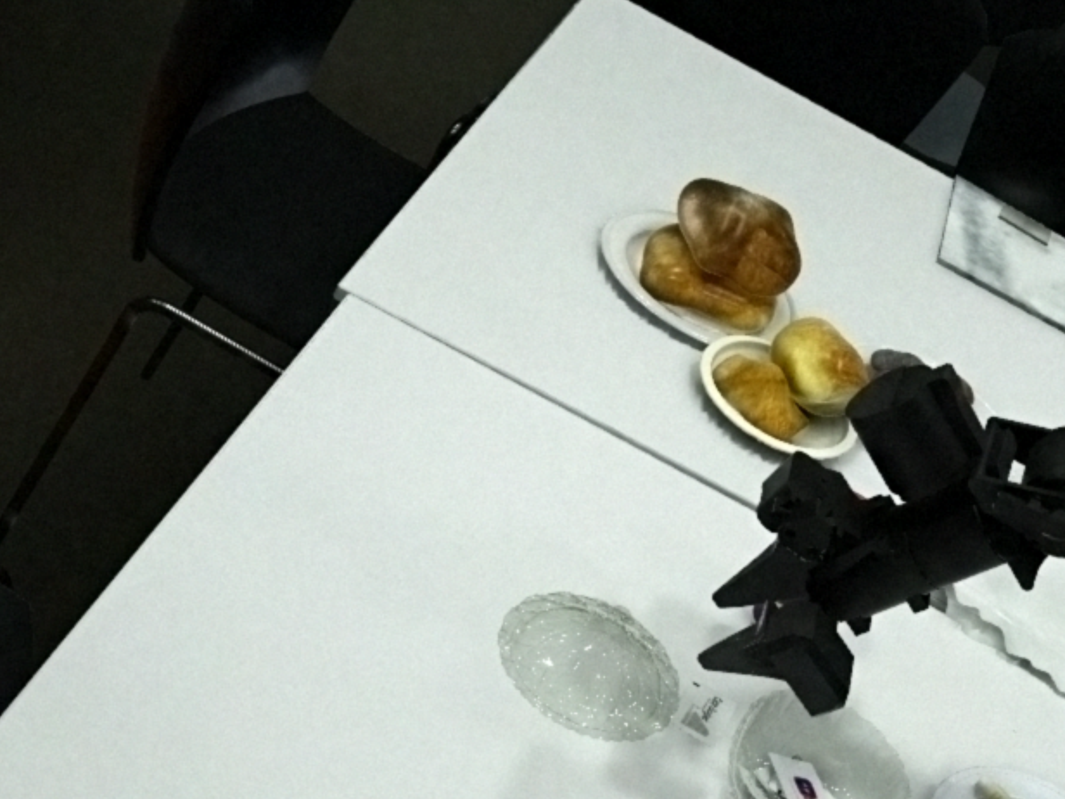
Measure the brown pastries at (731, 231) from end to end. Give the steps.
Actual size ≈ 11.7 cm
Edge pixels: (677, 205), (800, 266)
Apparent size = √((800 − 677)² + (266 − 205)²) = 137 px
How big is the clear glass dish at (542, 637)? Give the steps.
Actual size ≈ 12.7 cm
Edge pixels: (498, 640), (679, 692)
Apparent size = √((679 − 498)² + (692 − 640)²) = 188 px
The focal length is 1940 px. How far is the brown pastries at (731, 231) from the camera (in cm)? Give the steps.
Depth = focal length × actual size ÷ apparent size = 1940 × 11.7 ÷ 137 = 165.7 cm
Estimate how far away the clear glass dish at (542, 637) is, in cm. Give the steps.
Depth = focal length × actual size ÷ apparent size = 1940 × 12.7 ÷ 188 = 131.1 cm
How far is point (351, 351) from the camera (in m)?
1.41
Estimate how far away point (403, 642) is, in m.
1.23
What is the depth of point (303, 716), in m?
1.14
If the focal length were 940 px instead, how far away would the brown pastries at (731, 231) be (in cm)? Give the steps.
Depth = focal length × actual size ÷ apparent size = 940 × 11.7 ÷ 137 = 80.3 cm
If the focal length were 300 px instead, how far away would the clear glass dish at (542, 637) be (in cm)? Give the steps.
Depth = focal length × actual size ÷ apparent size = 300 × 12.7 ÷ 188 = 20.3 cm
